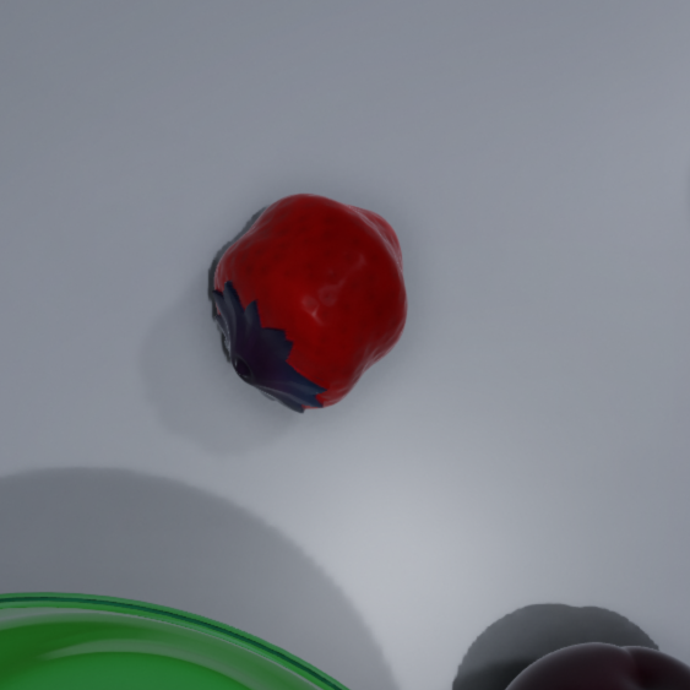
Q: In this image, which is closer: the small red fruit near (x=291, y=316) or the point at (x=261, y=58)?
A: The small red fruit near (x=291, y=316)
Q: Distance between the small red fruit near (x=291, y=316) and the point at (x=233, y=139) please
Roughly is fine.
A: Approx. 7 centimeters
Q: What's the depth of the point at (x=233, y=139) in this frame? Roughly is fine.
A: Approx. 22 centimeters
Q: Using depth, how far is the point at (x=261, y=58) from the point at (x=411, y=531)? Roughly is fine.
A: Approx. 12 centimeters
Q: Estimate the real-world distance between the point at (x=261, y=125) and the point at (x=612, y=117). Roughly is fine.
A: Approx. 9 centimeters
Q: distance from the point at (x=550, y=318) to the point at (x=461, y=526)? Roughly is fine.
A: Approx. 6 centimeters
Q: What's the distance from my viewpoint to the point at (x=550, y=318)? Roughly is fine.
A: Approx. 22 centimeters
